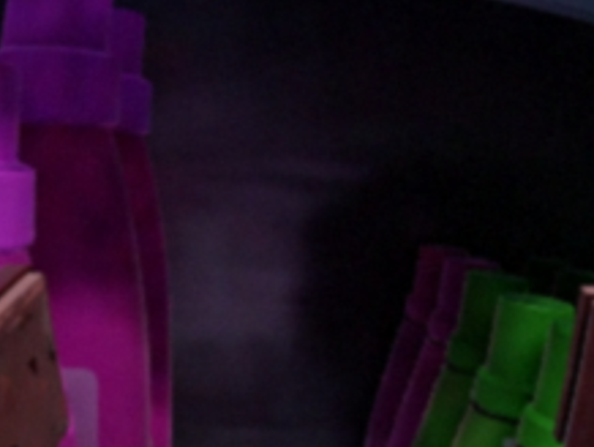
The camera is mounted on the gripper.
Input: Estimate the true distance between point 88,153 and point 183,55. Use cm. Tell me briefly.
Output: About 16.0 cm.
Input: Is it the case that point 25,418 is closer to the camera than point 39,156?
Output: Yep.
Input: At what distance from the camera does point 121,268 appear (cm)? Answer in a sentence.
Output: I'd say 24.0 cm.
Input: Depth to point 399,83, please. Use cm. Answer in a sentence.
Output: It's about 39.0 cm away.
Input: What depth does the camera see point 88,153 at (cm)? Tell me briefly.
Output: 23.2 cm from the camera.
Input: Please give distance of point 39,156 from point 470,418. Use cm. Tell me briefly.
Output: Estimated: 18.1 cm.
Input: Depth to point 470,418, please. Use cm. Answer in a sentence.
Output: I'd say 23.6 cm.
